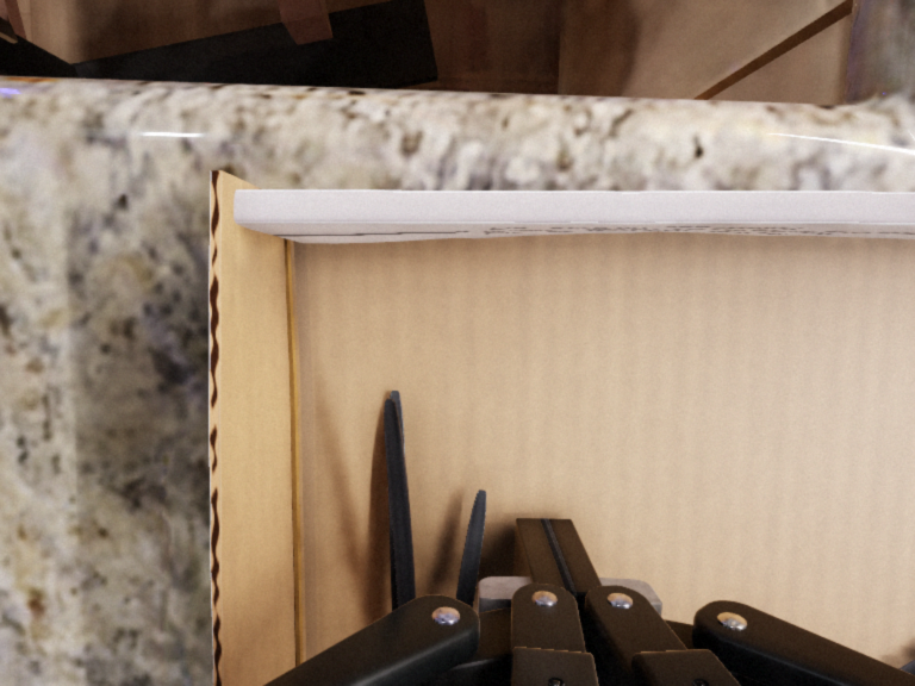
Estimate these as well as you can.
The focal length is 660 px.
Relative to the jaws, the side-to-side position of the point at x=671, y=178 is three centimetres to the right.
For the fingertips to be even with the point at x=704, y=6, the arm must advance twenty-four centimetres.
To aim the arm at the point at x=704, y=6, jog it twelve centimetres to the right and twenty-two centimetres up.
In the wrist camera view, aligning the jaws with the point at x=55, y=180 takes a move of twelve centimetres to the left and nine centimetres up.
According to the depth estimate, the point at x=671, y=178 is sixteen centimetres from the camera.
